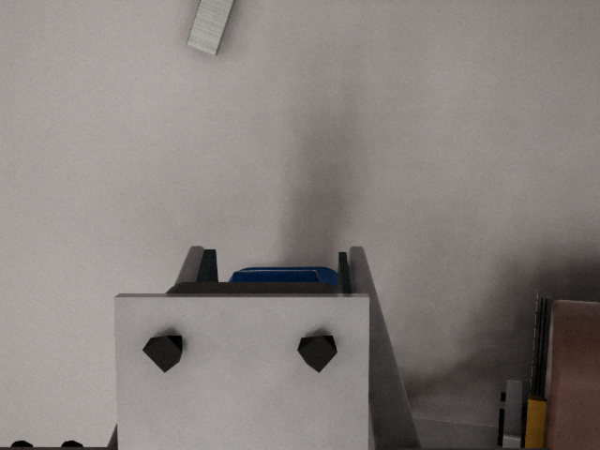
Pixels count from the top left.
State the lateral offset of the spot at pixel (276, 57) with respect to the gripper tips. Give it in cm. Tell me briefly.
0.3 centimeters left.
how far to the spot at pixel (441, 272) from the fingertips
Give it in cm. Tell me briefly.
Approximately 12.4 centimeters.
In your own frame, how far and which ways do you need to move to touch the spot at pixel (130, 103) in cm? Tell me briefly.
Approximately 6.2 centimeters left, 1.7 centimeters up and 10.1 centimeters forward.
Up or down, and how much, to bring the fingers in line with the spot at pixel (276, 57) in the wrist camera picture in cm? Answer in a sentence.
You need 3.4 centimeters up.
How far past the fingertips, in the pointing direction, is the spot at pixel (276, 57) in cm? Tell me briefly.
10.5 centimeters.
